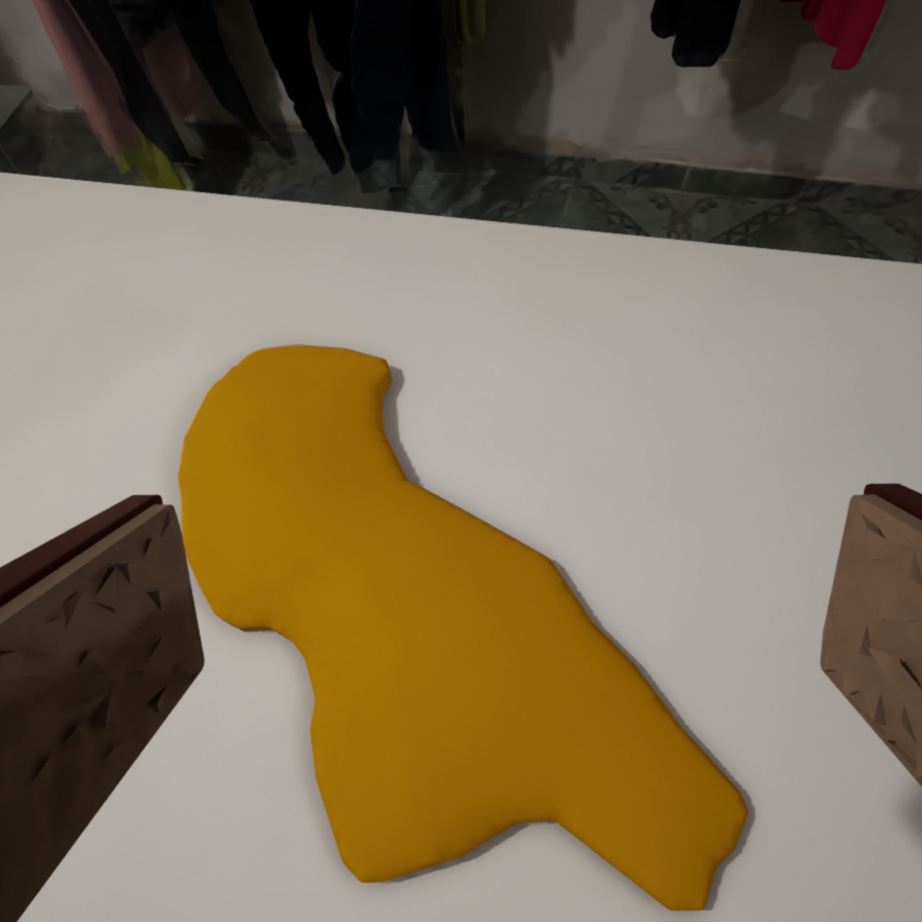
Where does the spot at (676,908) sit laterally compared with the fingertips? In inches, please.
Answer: right: 3.2
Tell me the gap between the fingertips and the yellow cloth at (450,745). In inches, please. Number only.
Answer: 9.2
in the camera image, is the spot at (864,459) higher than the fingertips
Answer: yes
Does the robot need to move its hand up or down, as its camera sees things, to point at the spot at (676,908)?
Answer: down
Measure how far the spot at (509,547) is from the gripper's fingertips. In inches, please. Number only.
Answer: 10.3
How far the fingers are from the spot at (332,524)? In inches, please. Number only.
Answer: 10.5
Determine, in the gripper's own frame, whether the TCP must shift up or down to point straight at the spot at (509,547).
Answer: down
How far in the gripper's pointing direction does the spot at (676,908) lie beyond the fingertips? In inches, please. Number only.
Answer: 5.1
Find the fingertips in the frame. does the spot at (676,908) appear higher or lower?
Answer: lower
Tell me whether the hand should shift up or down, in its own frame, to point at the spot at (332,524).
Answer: down
